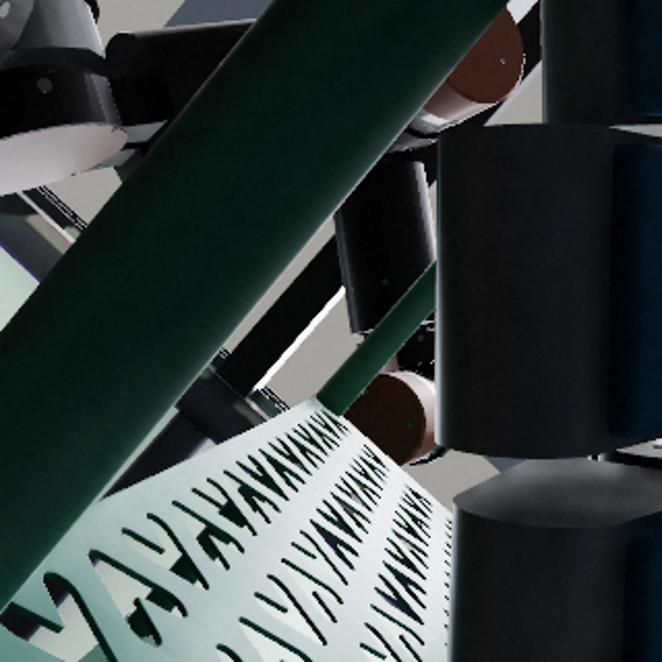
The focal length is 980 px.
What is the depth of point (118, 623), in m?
0.180
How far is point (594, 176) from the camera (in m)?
0.071
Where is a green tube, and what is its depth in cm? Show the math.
Location: (137, 321)
Edge pixels: (61, 256), (200, 372)
Size in the image = sqrt((200 - 61)**2 + (372 - 256)**2) = 181 px
Physical size ~ 1.9 cm
Depth = focal length * physical size / size in the image = 980 * 1.9 / 181 = 10.3 cm
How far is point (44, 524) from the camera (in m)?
0.101
